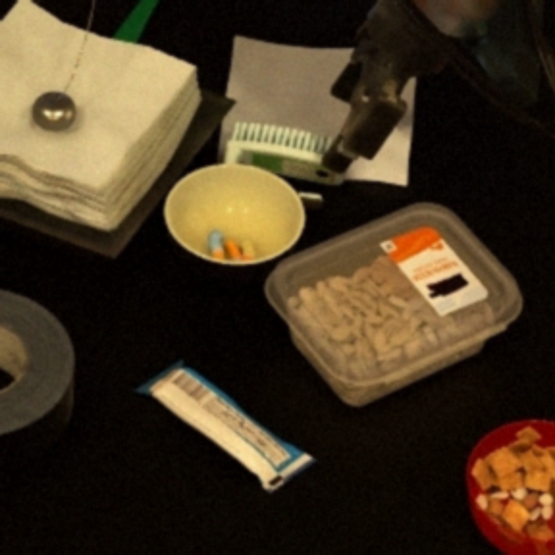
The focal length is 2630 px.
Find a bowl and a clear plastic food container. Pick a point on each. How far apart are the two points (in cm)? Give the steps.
Bowl: at (222, 201), depth: about 220.5 cm
Clear plastic food container: at (345, 305), depth: about 209.8 cm
Offset across the image: about 13.9 cm
Depth offset = 220.5 - 209.8 = 10.7 cm
Total distance = sqrt(offset across the image^2 + depth offset^2) = sqrt(13.9^2 + 10.7^2) = 17.5 cm
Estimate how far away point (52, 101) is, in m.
2.164
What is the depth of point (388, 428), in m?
2.103
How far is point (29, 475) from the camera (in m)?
2.025
